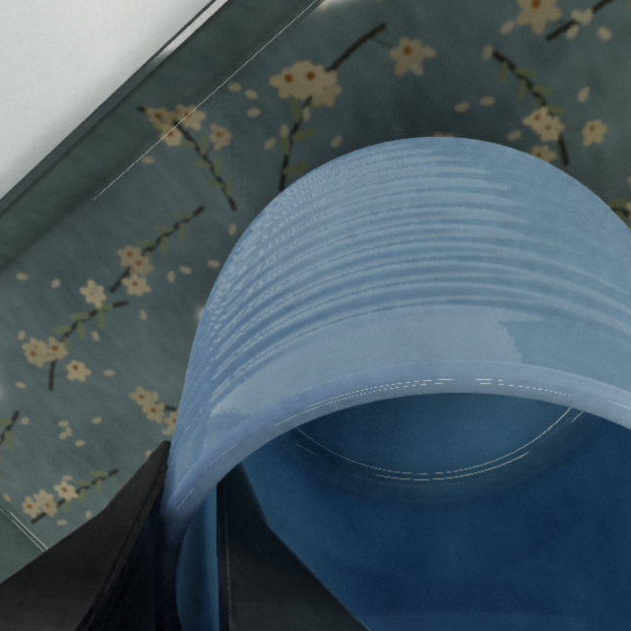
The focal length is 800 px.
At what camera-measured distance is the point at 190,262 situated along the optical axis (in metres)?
0.269

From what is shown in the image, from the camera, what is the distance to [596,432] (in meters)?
0.192

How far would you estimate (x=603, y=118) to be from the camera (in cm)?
24.3

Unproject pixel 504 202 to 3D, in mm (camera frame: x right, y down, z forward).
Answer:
(30, -18, 134)

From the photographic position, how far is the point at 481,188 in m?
0.138

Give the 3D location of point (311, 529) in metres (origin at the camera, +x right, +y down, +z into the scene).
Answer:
(-0.001, 0.051, 0.189)

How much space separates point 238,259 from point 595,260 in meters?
0.064

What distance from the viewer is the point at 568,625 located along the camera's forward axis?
0.159 m

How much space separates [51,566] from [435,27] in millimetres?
196

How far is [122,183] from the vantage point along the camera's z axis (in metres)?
0.259

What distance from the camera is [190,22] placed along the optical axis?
0.221 m

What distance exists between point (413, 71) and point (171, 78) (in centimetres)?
7.1

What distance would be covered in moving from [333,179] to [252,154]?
0.347 ft

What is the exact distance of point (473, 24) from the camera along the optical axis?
23.4cm

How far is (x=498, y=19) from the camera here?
23.4 centimetres

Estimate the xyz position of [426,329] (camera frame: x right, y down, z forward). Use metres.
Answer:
(0.014, 0.002, 0.102)

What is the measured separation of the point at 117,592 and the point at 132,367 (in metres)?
0.206

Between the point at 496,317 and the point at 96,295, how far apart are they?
0.200 m
